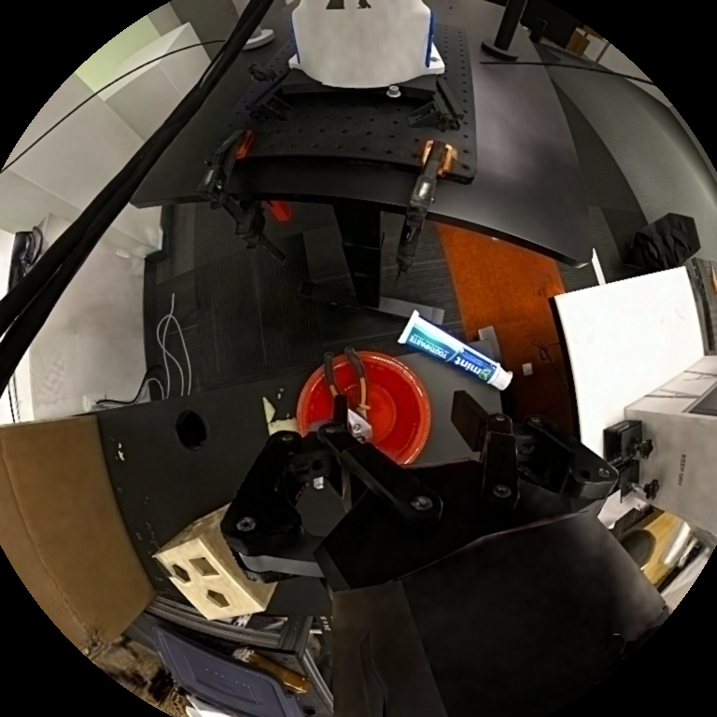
farthest of point 526,331 and the blue toothpaste tube at 443,341 = Point 526,331
nearer to lens (point 573,248 / point 138,496) = Point 573,248
the pliers at 365,429 z-depth = 38.1 centimetres
the black clamp at 630,442 or point 540,395 in front = The black clamp at 630,442
point 553,387 vs point 148,558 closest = Point 148,558
range to point 231,272 = 120.8 centimetres
3D dist the pliers at 365,429 to the blue toothpaste tube at 443,341 = 16.5 centimetres
straight-line distance point 231,272 to the black clamp at 630,442 = 158.8 centimetres
